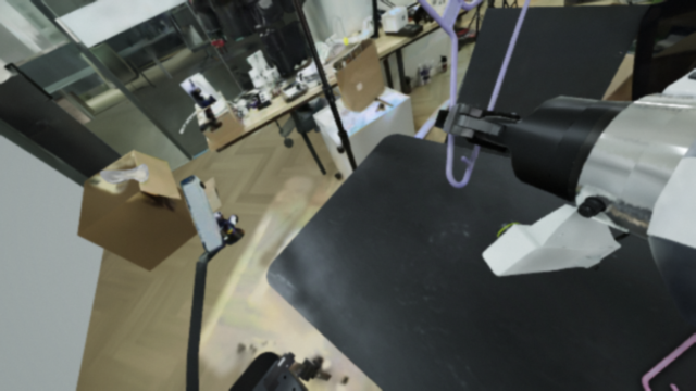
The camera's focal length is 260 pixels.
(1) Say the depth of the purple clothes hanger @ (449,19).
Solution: 326 mm.
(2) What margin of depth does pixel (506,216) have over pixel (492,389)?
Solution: 200 mm.
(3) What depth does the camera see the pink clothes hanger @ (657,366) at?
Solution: 429 mm.
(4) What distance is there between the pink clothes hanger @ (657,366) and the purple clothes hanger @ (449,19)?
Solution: 631 mm.
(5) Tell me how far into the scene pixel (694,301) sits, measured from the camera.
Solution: 79 mm.
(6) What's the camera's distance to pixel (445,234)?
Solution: 691 mm.
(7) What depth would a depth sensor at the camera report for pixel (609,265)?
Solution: 542 mm.
